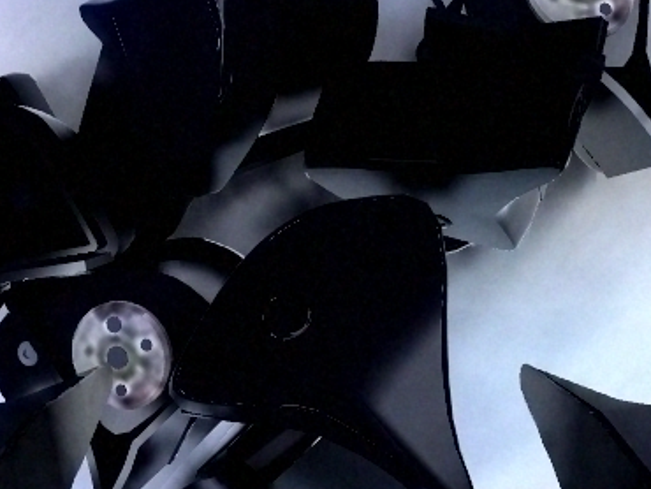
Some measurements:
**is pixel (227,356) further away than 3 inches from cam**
Yes.

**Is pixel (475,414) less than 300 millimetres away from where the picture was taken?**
Yes.

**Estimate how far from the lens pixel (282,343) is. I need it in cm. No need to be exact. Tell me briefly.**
From where the picture was taken, pixel (282,343) is about 12 centimetres away.

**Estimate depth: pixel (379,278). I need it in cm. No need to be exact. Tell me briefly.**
From where the picture was taken, pixel (379,278) is about 12 centimetres away.

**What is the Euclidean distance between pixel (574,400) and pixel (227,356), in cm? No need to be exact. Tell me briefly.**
Going straight from pixel (574,400) to pixel (227,356) covers 6 centimetres.

